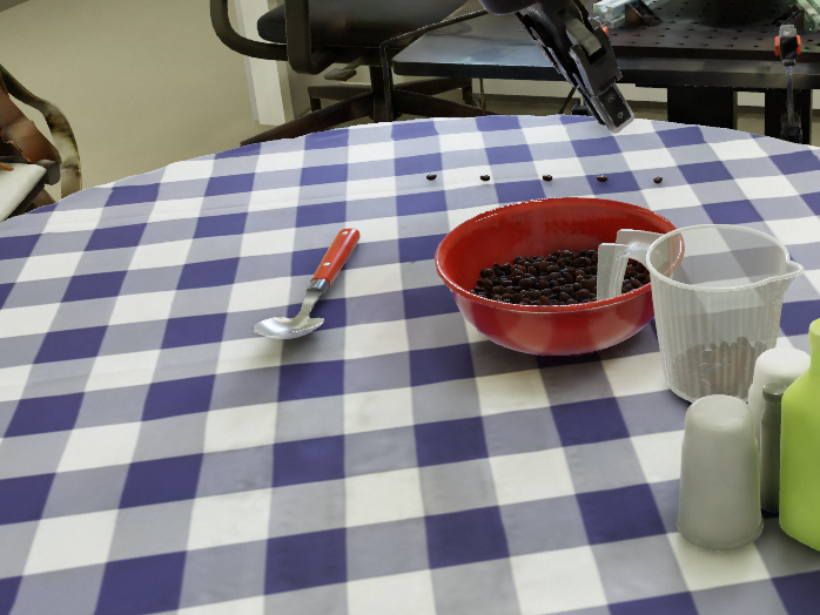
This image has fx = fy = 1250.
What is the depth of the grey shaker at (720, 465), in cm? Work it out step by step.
Actual size ≈ 7.8 cm
Endpoints: (720, 394), (720, 551)
Size in the image = 551 - 394 = 157 px
Depth = focal length × actual size / size in the image = 1250 × 7.8 / 157 = 62.1 cm
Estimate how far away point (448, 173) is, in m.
1.090
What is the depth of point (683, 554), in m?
0.620
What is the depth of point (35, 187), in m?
1.503
